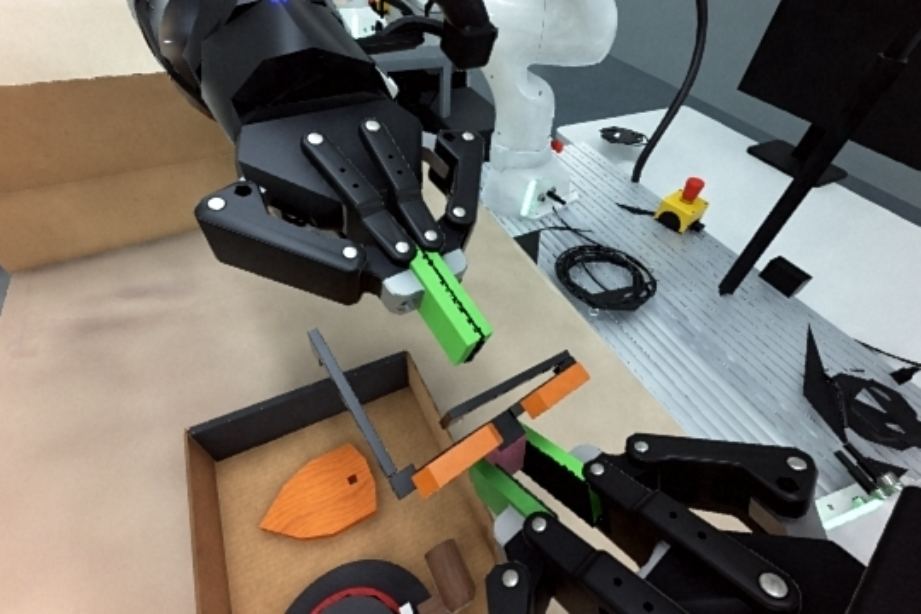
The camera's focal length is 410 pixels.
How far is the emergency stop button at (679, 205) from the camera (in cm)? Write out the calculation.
True size ≈ 10.2 cm
Endpoints: (660, 205), (709, 205)
Apparent size = 709 − 660 = 49 px
Depth = focal length × true size ÷ apparent size = 410 × 10.2 ÷ 49 = 85.3 cm
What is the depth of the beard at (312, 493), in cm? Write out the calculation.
True size ≈ 6.5 cm
Endpoints: (300, 469), (334, 537)
Apparent size = √((334 − 300)² + (537 − 469)²) = 76 px
Depth = focal length × true size ÷ apparent size = 410 × 6.5 ÷ 76 = 35.1 cm
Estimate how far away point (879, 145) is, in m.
1.04
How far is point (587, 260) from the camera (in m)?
0.79
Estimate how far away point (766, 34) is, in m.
1.18
